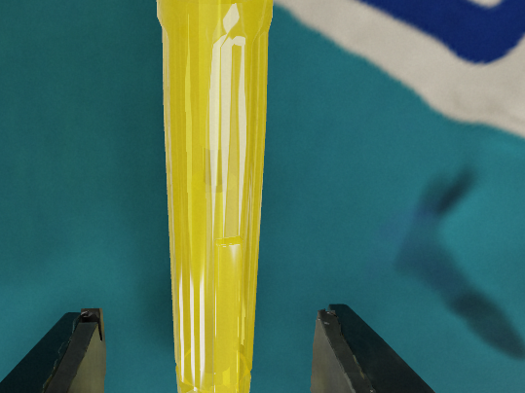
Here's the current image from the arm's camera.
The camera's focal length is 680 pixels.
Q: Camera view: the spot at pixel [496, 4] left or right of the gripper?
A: right
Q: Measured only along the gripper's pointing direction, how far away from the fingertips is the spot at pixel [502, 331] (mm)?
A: 31
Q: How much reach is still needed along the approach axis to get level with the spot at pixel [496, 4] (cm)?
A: 3.0
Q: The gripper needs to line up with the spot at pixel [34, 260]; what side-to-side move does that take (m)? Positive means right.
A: -0.027
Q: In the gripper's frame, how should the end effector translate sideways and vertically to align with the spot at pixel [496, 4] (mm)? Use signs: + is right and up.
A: 44, 41
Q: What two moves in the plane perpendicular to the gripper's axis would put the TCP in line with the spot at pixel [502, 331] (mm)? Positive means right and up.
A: 60, -29
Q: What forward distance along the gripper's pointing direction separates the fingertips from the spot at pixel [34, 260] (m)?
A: 0.013
